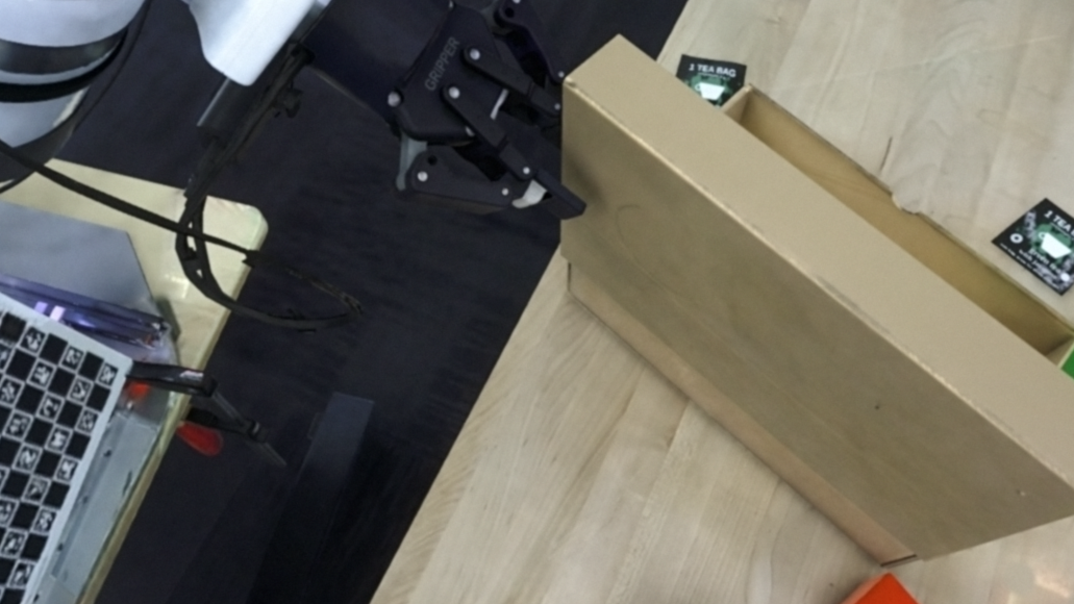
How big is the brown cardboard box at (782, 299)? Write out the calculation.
Physical size ≈ 31.7 cm
Opposite edges: (562, 136), (1071, 515)
Size in the image = √((1071 - 562)² + (515 - 136)²) = 635 px
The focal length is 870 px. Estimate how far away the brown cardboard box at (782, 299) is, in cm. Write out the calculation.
Distance from the camera = focal length × physical size / size in the image = 870 × 31.7 / 635 = 43.4 cm
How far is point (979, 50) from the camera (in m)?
0.844
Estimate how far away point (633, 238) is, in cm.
52.4
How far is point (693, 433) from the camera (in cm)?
67.3
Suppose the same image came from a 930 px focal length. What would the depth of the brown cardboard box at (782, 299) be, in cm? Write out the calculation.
Distance from the camera = focal length × physical size / size in the image = 930 × 31.7 / 635 = 46.4 cm
